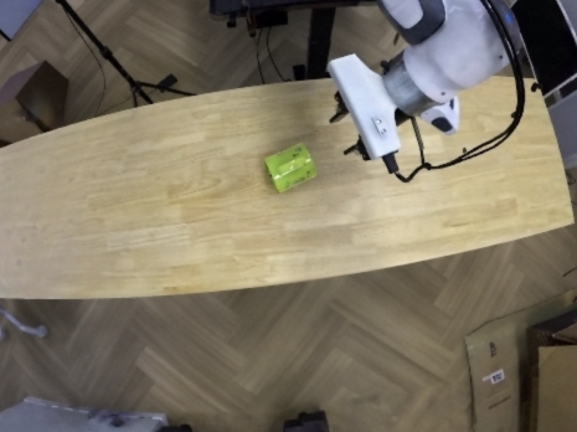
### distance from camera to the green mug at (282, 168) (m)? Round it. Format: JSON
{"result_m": 0.7}

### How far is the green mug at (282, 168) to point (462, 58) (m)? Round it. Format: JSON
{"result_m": 0.4}

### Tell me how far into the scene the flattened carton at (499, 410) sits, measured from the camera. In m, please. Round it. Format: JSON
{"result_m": 1.3}

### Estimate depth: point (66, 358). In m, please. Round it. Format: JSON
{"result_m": 1.4}

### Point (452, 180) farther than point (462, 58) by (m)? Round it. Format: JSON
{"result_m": 0.5}

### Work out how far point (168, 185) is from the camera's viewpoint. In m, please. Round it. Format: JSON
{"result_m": 0.8}

